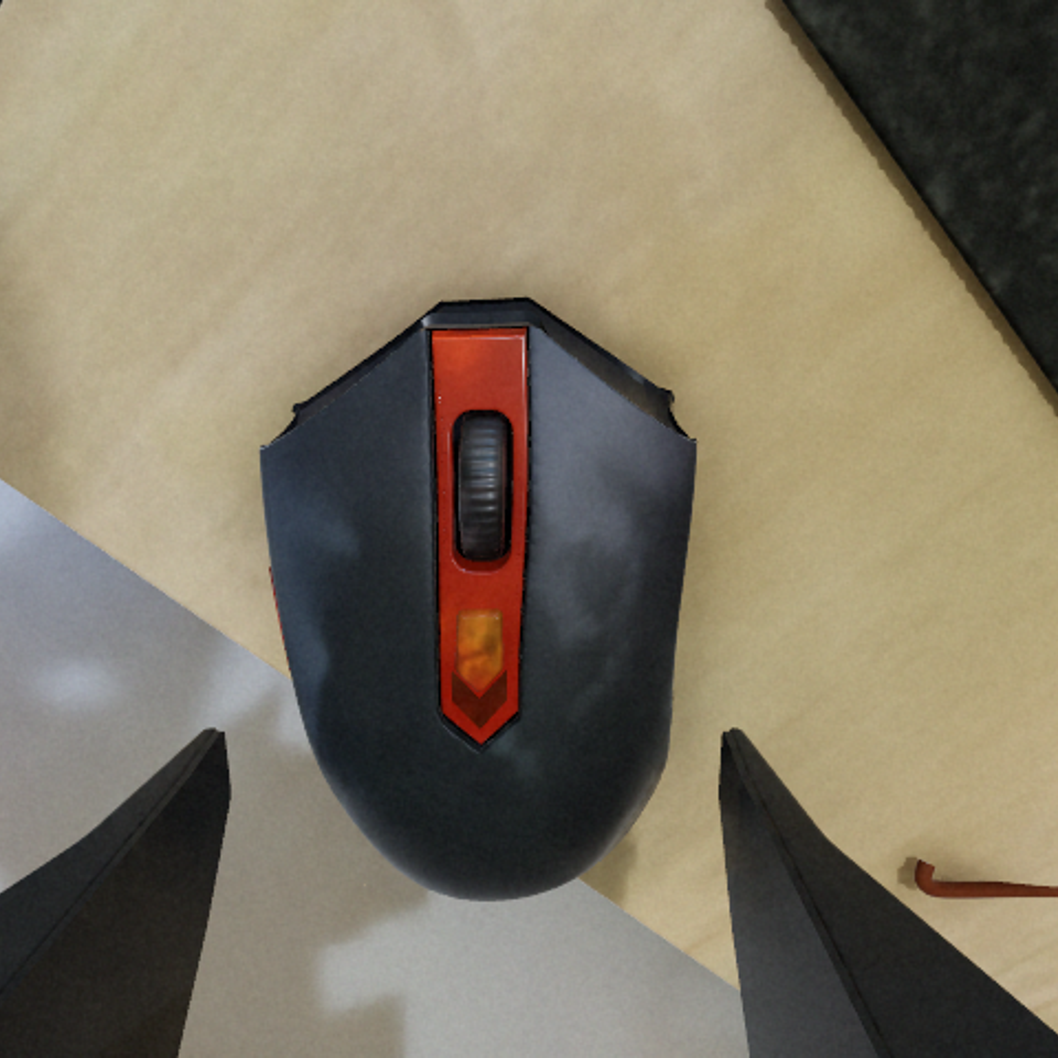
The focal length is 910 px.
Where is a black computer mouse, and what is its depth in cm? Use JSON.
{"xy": [413, 490], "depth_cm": 12.7}
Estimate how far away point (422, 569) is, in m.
0.128
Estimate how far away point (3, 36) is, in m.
0.124
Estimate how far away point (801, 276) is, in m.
0.139
